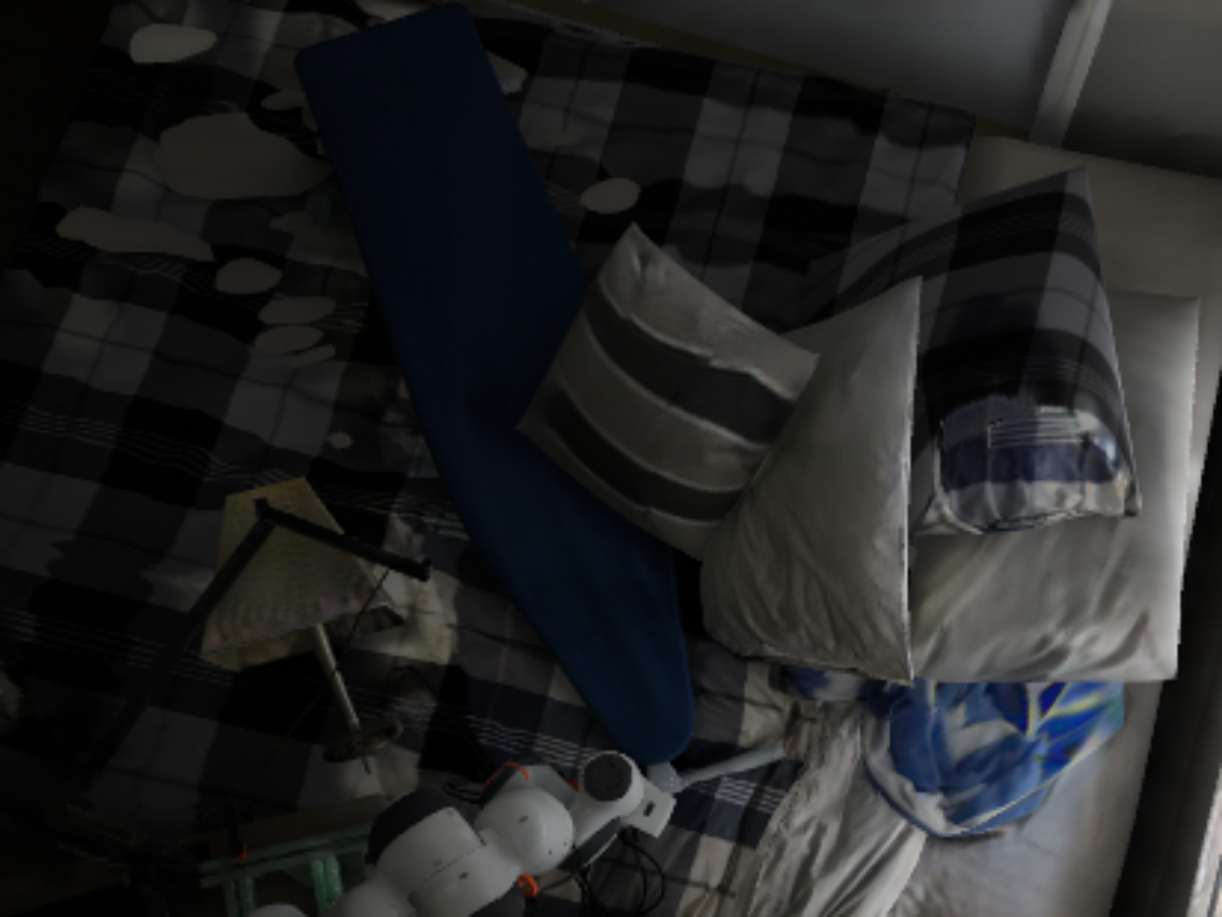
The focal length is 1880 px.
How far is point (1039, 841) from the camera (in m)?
2.977
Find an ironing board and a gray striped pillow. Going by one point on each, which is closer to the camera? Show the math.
Ironing board: pixel (416, 132), depth ≈ 314.4 cm
Gray striped pillow: pixel (665, 354), depth ≈ 279.9 cm
Depths: 279.9 < 314.4
Closer: gray striped pillow
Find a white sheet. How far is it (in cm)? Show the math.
Pixel: (849, 829)
Edges: (756, 852), (889, 913)
Apparent span = √((889 - 756)² + (913 - 852)²) = 146 px
Actual span ≈ 22.7 cm
Depth = focal length · actual span / apparent span = 1880 · 22.7 / 146 = 292.3 cm
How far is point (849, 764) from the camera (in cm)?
299.1
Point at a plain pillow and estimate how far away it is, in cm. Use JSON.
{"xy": [831, 526], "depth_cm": 277.7}
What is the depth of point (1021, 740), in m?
2.945
